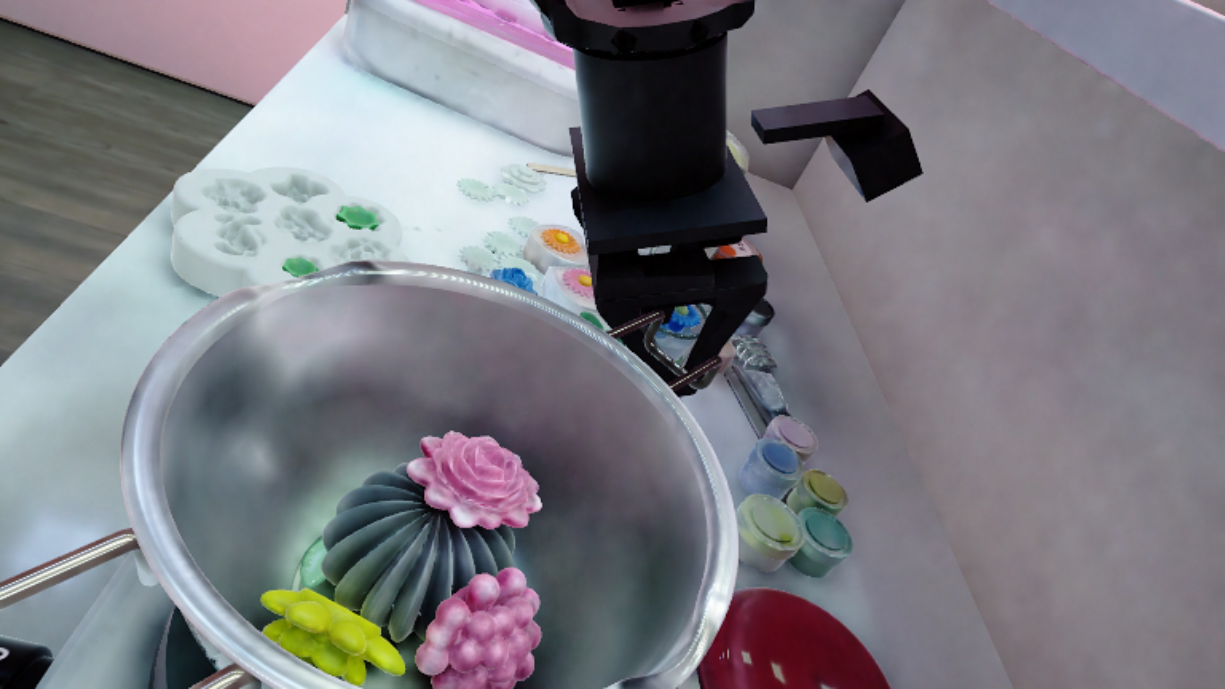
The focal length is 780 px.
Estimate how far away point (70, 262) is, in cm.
141.6
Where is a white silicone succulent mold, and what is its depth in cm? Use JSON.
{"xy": [227, 232], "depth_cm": 39.7}
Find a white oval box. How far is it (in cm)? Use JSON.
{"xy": [531, 123], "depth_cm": 65.4}
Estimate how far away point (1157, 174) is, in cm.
40.7
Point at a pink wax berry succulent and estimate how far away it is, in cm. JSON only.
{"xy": [458, 654], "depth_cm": 19.0}
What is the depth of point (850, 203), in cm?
71.3
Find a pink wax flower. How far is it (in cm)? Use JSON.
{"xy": [498, 480], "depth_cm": 21.0}
